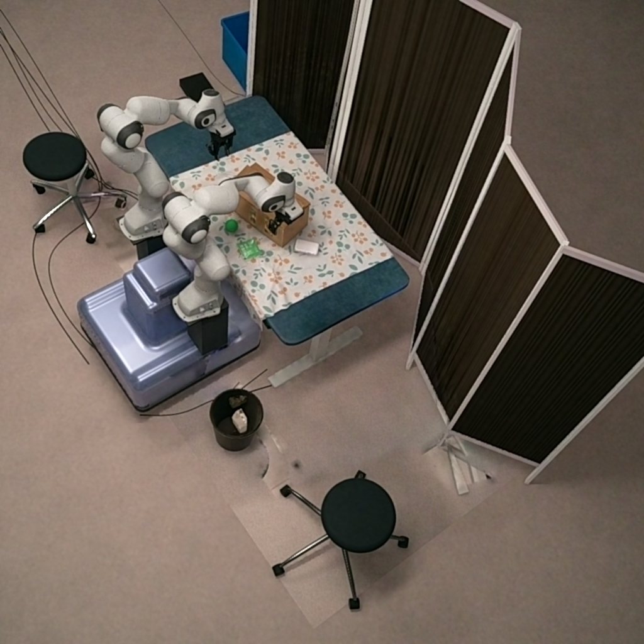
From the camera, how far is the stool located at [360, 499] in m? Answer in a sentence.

I'd estimate 3.48 meters.

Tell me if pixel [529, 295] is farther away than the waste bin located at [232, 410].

no

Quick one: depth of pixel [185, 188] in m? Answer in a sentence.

I'd say 3.89 meters.

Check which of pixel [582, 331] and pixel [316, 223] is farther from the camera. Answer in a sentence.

Pixel [316, 223] lies farther out.

